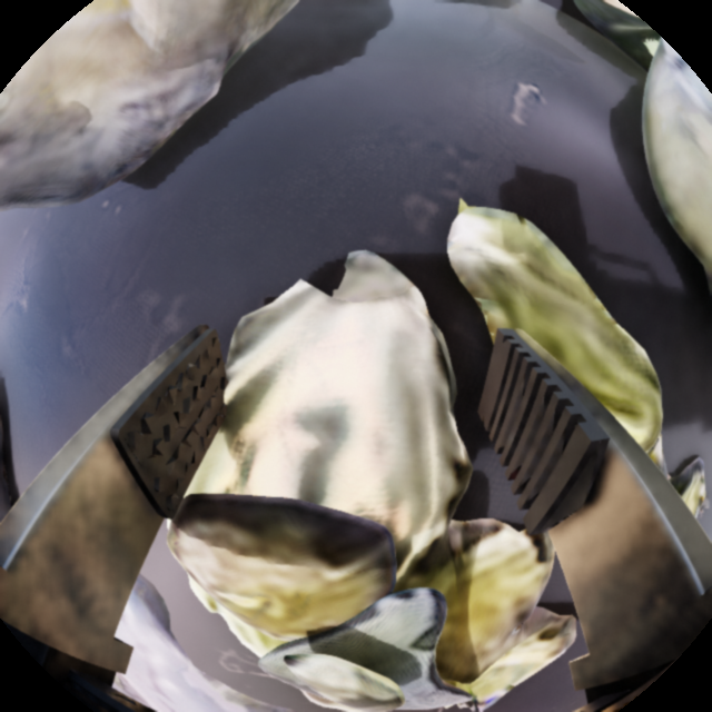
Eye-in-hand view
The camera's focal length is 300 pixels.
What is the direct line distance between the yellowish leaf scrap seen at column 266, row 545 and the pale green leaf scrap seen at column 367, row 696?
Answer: 5.2 centimetres
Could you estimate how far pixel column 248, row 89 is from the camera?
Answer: 9.4 centimetres
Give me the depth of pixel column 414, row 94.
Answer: 9.1 centimetres
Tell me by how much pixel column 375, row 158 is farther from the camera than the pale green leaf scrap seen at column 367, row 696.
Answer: 4.8 centimetres
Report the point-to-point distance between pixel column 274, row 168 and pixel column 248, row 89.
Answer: 5.9 centimetres
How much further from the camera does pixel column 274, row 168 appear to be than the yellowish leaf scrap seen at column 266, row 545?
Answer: 4.0 centimetres
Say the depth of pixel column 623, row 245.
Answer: 8.4 centimetres
